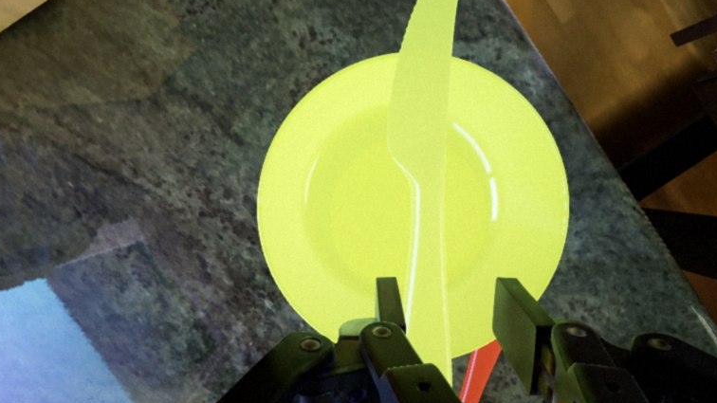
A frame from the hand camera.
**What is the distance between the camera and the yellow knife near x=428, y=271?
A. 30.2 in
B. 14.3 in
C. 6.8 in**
C.

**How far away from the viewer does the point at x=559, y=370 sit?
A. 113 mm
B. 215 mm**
A.

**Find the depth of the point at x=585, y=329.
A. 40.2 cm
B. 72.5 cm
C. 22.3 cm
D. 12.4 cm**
D.

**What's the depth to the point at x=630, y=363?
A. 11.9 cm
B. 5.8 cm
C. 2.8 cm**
A.

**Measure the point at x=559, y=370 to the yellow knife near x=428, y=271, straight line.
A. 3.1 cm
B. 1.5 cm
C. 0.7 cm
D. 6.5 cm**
D.

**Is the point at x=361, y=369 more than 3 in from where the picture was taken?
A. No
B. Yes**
B.

